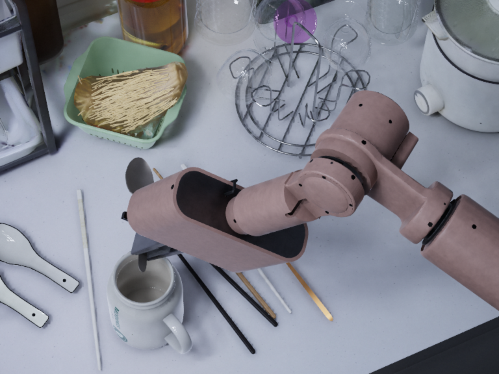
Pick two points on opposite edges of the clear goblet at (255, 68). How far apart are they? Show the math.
Real size ≈ 5.3 cm
Edges: (237, 51), (269, 82)
Size in pixels = sqrt((269 - 237)^2 + (82 - 51)^2) = 45 px
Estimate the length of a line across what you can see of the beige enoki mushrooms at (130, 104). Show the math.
Real size ≈ 12.0 cm
Edges: (80, 112), (179, 97)
Size in pixels = sqrt((179 - 80)^2 + (112 - 97)^2) = 100 px
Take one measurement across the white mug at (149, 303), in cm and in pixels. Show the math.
Real size ≈ 8.1 cm
Edges: (109, 310), (183, 298)
Size in pixels = sqrt((183 - 109)^2 + (310 - 298)^2) = 75 px
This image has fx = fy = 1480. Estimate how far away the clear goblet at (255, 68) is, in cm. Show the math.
Depth = focal length * real size / size in pixels = 1480 * 5.3 / 45 = 174.3 cm
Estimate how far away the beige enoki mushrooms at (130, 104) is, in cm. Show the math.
Depth = focal length * real size / size in pixels = 1480 * 12.0 / 100 = 177.6 cm
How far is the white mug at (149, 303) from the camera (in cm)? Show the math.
Depth = focal length * real size / size in pixels = 1480 * 8.1 / 75 = 159.8 cm
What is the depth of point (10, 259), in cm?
168.7
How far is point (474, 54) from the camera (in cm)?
163.7
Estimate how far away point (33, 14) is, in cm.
167.8
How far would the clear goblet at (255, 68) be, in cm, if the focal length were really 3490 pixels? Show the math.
Depth = focal length * real size / size in pixels = 3490 * 5.3 / 45 = 411.0 cm
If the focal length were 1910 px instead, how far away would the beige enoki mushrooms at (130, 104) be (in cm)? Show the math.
Depth = focal length * real size / size in pixels = 1910 * 12.0 / 100 = 229.2 cm
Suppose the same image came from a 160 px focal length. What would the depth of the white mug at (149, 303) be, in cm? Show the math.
Depth = focal length * real size / size in pixels = 160 * 8.1 / 75 = 17.3 cm
